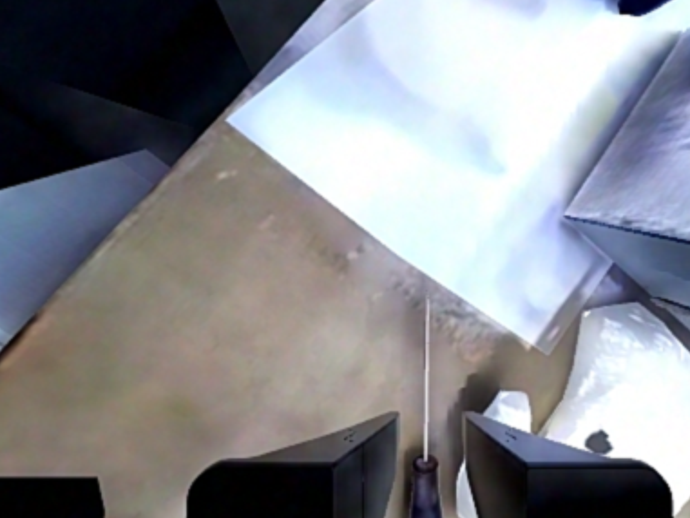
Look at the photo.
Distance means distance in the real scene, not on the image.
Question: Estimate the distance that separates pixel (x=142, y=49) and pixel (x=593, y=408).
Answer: 17.5 inches

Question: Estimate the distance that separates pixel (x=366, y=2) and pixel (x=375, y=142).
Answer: 2.2 inches

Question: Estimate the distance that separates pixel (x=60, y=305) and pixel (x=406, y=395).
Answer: 5.4 inches

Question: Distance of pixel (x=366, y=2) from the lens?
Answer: 5.8 inches

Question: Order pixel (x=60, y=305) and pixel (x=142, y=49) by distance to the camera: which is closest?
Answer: Pixel (x=60, y=305)

